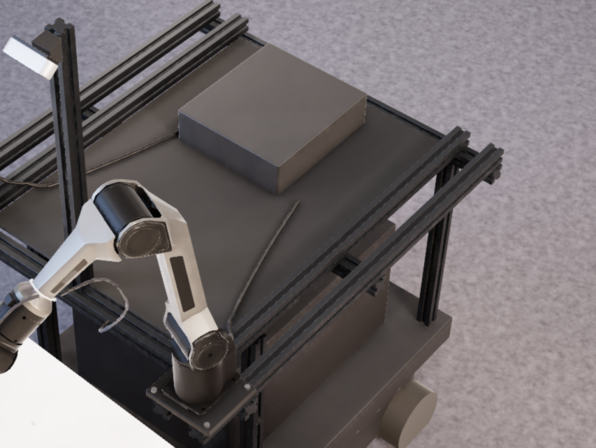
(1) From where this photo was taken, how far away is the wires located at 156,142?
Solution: The wires located at 156,142 appear at a camera distance of 2.74 m.
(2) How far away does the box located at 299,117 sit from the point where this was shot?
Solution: From where the picture was taken, the box located at 299,117 is about 2.70 m away.
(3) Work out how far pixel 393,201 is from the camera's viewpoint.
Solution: Judging by eye, pixel 393,201 is 2.63 m from the camera.
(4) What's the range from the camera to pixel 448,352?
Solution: The photo places pixel 448,352 at a depth of 3.36 m.
